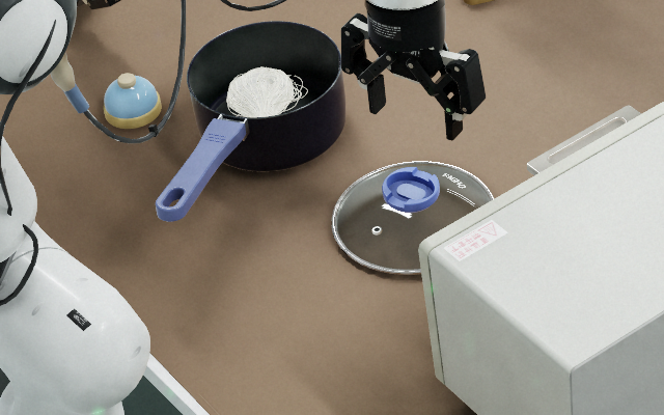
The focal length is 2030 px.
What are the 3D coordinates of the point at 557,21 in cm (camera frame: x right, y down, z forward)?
(26.1, -21.5, 234.9)

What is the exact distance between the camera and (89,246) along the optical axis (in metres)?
2.146

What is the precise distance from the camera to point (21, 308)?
167.7 centimetres

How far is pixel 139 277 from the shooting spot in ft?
6.897

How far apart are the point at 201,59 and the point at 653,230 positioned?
652mm

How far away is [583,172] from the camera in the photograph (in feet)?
6.087

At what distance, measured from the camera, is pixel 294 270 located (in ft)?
6.843

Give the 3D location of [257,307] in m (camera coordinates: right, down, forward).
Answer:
(-0.075, 0.101, 2.051)

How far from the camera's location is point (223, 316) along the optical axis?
2.046 m

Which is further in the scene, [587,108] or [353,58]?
[587,108]

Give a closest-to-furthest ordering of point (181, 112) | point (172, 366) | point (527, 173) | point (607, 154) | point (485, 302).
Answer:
point (485, 302), point (607, 154), point (172, 366), point (527, 173), point (181, 112)

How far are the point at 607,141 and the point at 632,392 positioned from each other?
0.257 meters

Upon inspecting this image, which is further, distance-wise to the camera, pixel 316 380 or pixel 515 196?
pixel 316 380

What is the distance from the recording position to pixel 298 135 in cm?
216.8

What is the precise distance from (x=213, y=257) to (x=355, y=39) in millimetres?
294

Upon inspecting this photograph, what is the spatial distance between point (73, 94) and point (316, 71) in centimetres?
75.3

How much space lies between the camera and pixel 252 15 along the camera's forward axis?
2421 millimetres
